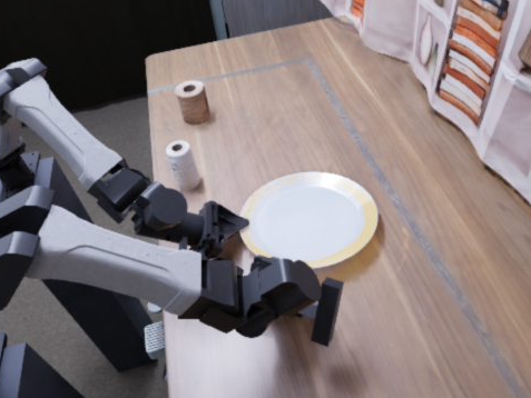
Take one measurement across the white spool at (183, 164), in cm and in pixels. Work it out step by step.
Physical size ≈ 10.6 cm
Opposite edges: (175, 141), (191, 188)
Apparent size = √((191 - 175)² + (188 - 141)²) = 50 px
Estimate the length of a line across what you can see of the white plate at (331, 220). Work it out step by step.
Physical size ≈ 26.0 cm
Opposite edges: (245, 202), (373, 233)
Apparent size = √((373 - 245)² + (233 - 202)²) = 132 px
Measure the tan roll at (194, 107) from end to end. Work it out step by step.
Physical size ≈ 10.9 cm
Opposite edges: (187, 81), (199, 124)
Apparent size = √((199 - 187)² + (124 - 81)²) = 45 px
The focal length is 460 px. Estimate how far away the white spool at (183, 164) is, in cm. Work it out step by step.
Distance from the camera = focal length · physical size / apparent size = 460 · 10.6 / 50 = 97.5 cm
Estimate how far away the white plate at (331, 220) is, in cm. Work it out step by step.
Distance from the camera = focal length · physical size / apparent size = 460 · 26.0 / 132 = 90.6 cm
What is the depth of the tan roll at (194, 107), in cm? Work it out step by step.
Distance from the camera = focal length · physical size / apparent size = 460 · 10.9 / 45 = 111.4 cm
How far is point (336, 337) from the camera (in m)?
0.714
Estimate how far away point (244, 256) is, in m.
0.843
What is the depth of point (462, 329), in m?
0.702
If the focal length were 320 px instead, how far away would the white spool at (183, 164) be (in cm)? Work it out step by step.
Distance from the camera = focal length · physical size / apparent size = 320 · 10.6 / 50 = 67.8 cm
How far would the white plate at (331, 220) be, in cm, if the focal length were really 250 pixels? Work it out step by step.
Distance from the camera = focal length · physical size / apparent size = 250 · 26.0 / 132 = 49.2 cm
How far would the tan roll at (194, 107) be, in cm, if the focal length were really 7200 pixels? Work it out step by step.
Distance from the camera = focal length · physical size / apparent size = 7200 · 10.9 / 45 = 1744.0 cm
